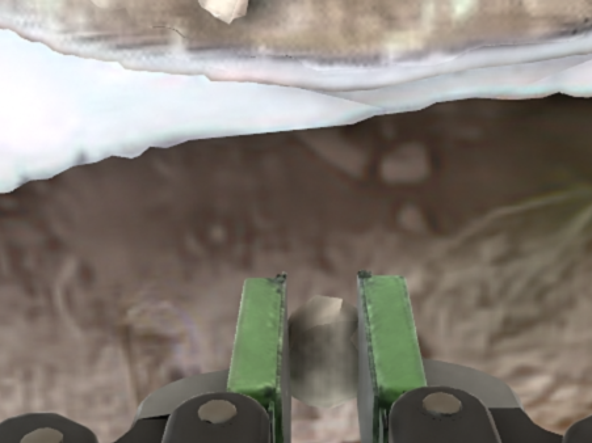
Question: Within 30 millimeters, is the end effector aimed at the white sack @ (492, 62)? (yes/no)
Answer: No

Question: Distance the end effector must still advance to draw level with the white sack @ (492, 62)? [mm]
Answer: 128 millimeters

